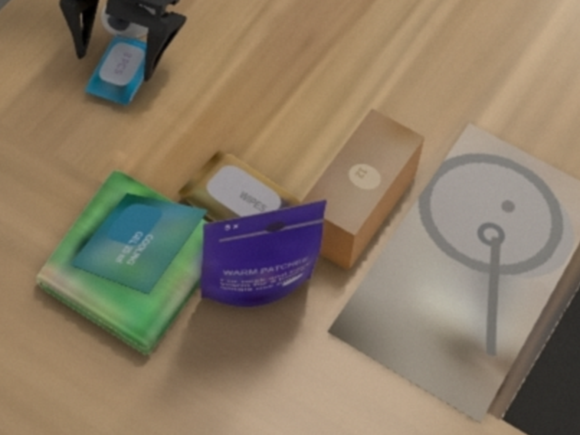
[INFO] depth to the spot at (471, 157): 5 ft
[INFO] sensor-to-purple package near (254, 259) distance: 4 ft
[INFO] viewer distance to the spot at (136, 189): 4 ft
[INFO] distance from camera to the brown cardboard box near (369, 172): 4 ft
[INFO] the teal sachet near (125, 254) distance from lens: 4 ft
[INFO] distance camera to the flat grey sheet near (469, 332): 4 ft
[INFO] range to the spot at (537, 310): 4 ft
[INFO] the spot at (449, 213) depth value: 4 ft
